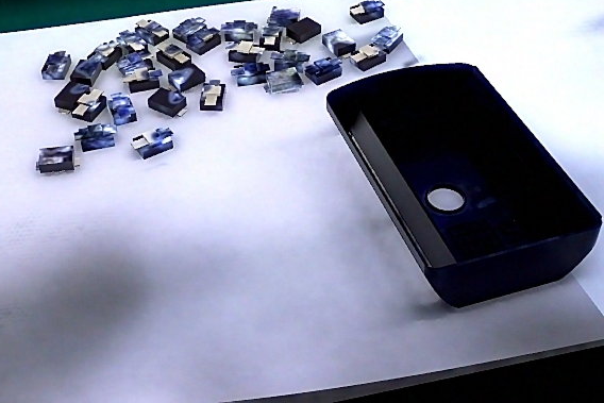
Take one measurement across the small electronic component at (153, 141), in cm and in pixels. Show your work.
Physical size ≈ 3.4 cm
Edge pixels: (135, 149), (174, 134)
Size in the image = √((174 − 135)² + (149 − 134)²) = 42 px
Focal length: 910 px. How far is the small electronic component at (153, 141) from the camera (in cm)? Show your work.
Distance = focal length × physical size ÷ size in the image = 910 × 3.4 ÷ 42 = 73.7 cm
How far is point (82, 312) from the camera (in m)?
0.605
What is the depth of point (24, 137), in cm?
74.2
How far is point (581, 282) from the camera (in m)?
0.614
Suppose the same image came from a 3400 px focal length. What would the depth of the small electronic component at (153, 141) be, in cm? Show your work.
Distance = focal length × physical size ÷ size in the image = 3400 × 3.4 ÷ 42 = 275.2 cm
